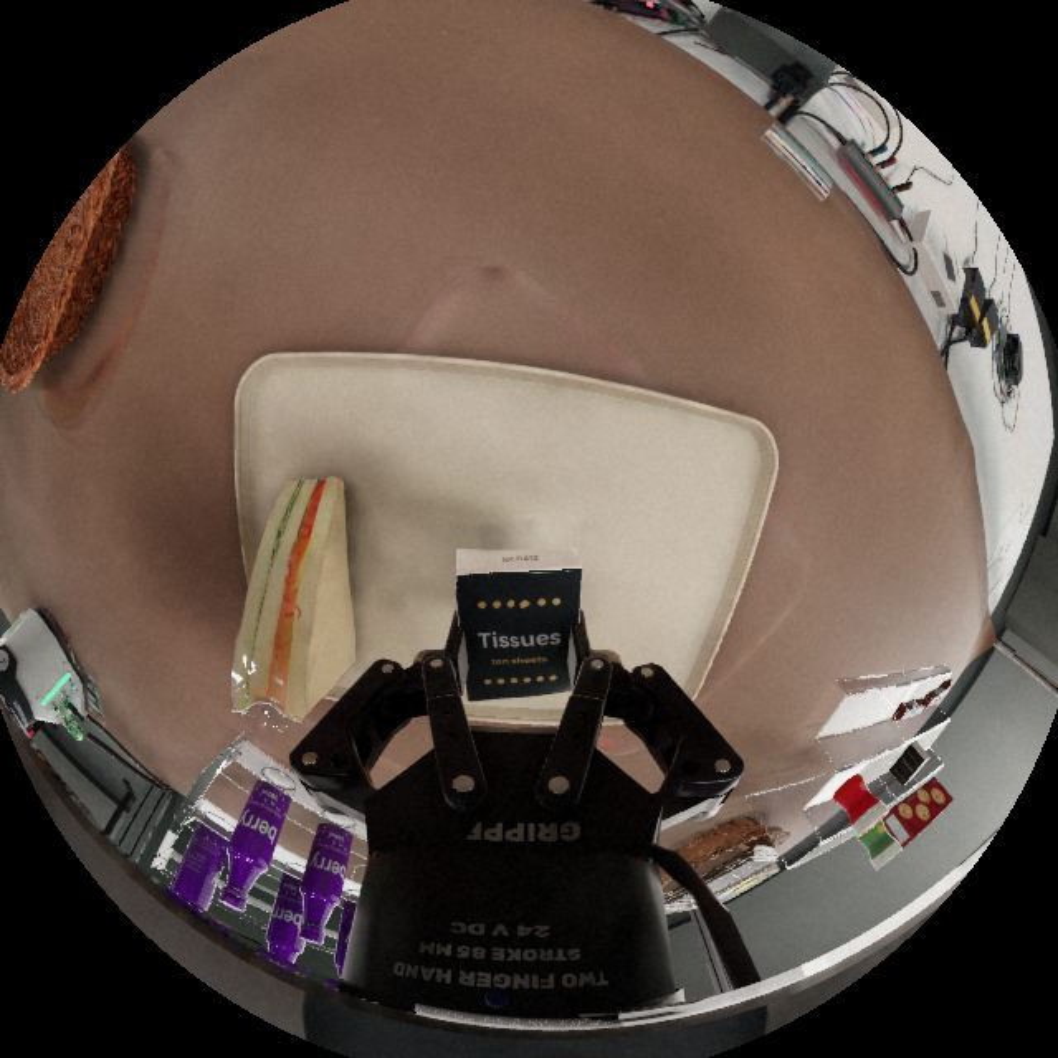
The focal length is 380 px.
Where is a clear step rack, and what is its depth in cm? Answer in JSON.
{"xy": [822, 827], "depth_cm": 28.7}
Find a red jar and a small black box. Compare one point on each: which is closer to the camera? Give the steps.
Red jar: at (848, 799), depth ≈ 29.3 cm
Small black box: at (508, 645), depth ≈ 16.7 cm
Depths: 16.7 < 29.3
Closer: small black box
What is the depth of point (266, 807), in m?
0.270
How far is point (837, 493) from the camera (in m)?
0.267
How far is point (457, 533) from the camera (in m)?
0.247
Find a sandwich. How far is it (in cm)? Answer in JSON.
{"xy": [311, 615], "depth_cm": 18.1}
